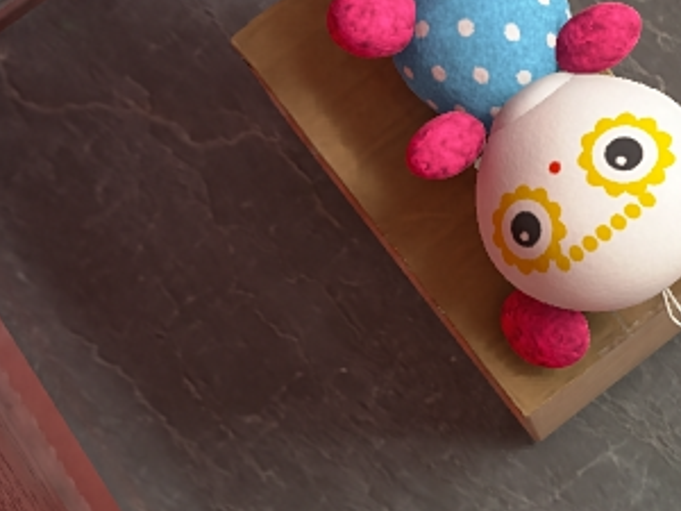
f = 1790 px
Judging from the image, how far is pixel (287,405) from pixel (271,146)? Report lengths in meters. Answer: Close to 0.149m.
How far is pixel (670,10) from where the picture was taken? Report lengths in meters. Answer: Maybe 1.008m.
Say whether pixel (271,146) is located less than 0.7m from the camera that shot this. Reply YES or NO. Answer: NO
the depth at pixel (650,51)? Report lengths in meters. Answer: It's about 1.006m away.
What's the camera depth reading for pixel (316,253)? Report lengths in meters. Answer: Estimated at 1.018m.
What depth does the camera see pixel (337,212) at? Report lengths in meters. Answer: The depth is 1.020m.
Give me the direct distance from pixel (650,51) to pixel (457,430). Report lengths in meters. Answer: I'd say 0.239m.
